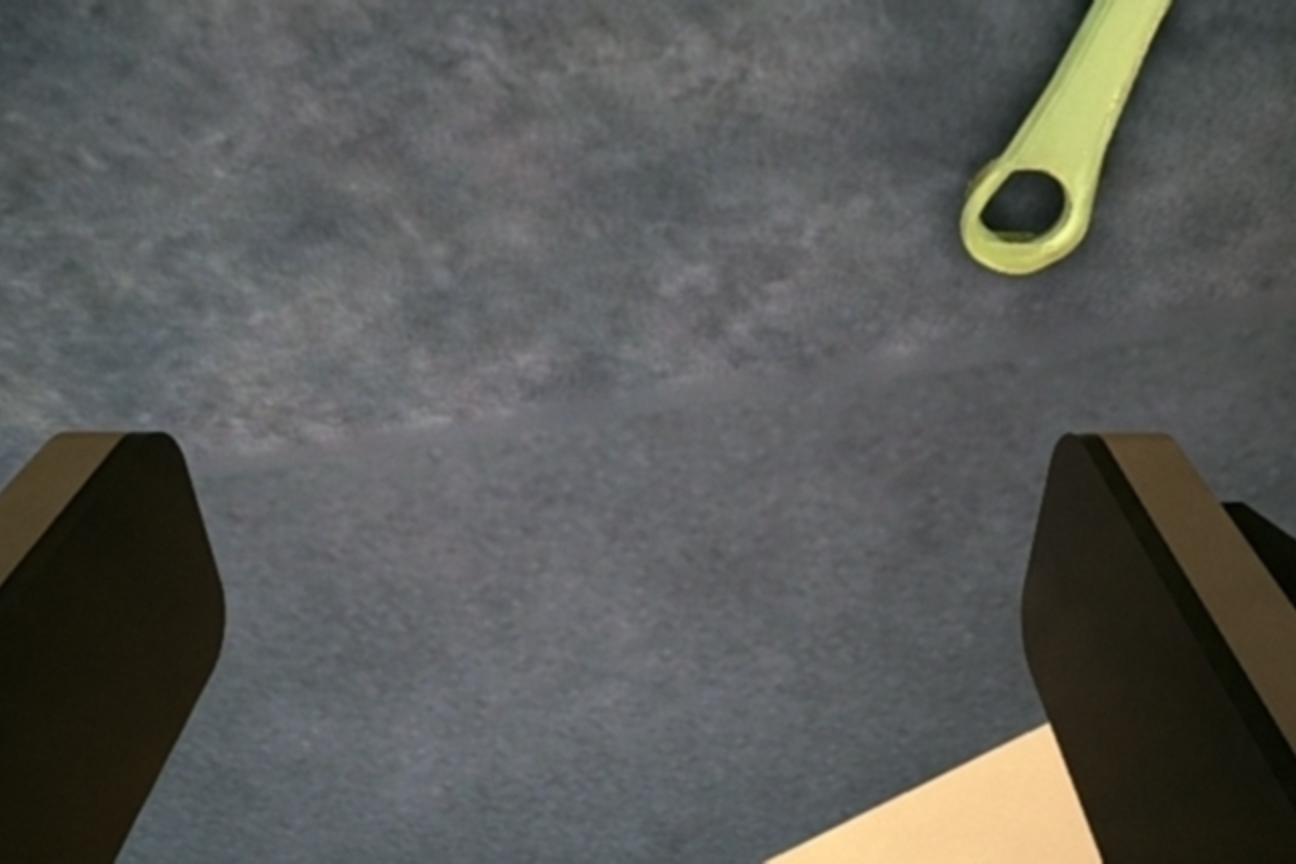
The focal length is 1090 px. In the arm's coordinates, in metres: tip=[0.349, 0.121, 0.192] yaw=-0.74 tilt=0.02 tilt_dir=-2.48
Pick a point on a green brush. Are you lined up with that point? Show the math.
Green brush: pixel (1117, 27)
Going straight down, the gripper lands at: (664, 5)
Gap right in the picture ≈ 0.098 m
Gap up in the picture ≈ -0.003 m
Picture right, in the arm's axes = (cos(yaw), sin(yaw)) = (cos(-0.74), sin(-0.74)) = (0.738, -0.674)
Picture up, in the arm's axes = (-sin(yaw), cos(yaw)) = (0.674, 0.738)
Move = gap right * picture right + gap up * picture up = 0.098 * (0.738, -0.674) + (-0.003) * (0.674, 0.738) = (0.070, -0.068) m
Target = tip + move = (0.349, 0.121) + (0.070, -0.068) = (0.419, 0.053) m
Length of the move = sqrt(0.070^2 + (-0.068)^2) = 0.098 m
Lined up (within 0.02 m)? 0.098 >= 0.02, so no
